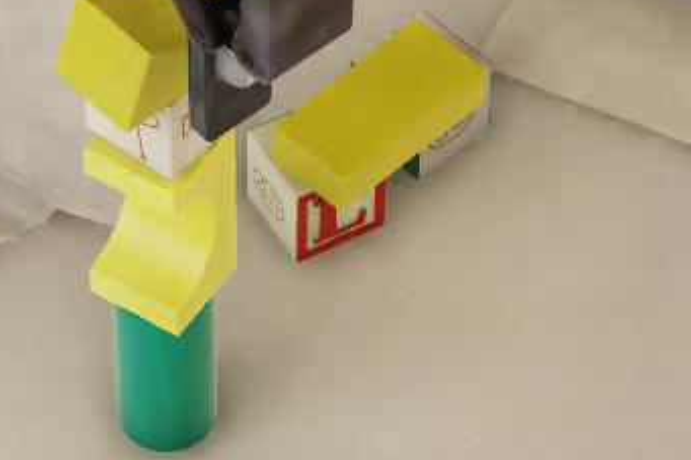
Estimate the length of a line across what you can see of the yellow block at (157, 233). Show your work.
True size ≈ 3.4 cm
Opposite edges: (111, 236), (236, 230)
Apparent size = √((236 - 111)² + (236 - 230)²) = 125 px
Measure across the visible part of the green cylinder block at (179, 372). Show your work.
True size ≈ 2.8 cm
Opposite edges: (115, 376), (216, 371)
Apparent size = √((216 - 115)² + (376 - 371)²) = 101 px
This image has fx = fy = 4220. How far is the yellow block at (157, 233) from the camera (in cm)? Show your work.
Distance from the camera = focal length · true size / apparent size = 4220 · 3.4 / 125 = 114.8 cm
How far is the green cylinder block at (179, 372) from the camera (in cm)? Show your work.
Distance from the camera = focal length · true size / apparent size = 4220 · 2.8 / 101 = 117.0 cm
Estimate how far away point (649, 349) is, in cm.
121.1
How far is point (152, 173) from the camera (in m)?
1.103
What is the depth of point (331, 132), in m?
1.209
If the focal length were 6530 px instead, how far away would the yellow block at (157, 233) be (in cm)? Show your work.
Distance from the camera = focal length · true size / apparent size = 6530 · 3.4 / 125 = 177.6 cm
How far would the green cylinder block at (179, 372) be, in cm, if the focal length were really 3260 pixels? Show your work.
Distance from the camera = focal length · true size / apparent size = 3260 · 2.8 / 101 = 90.4 cm
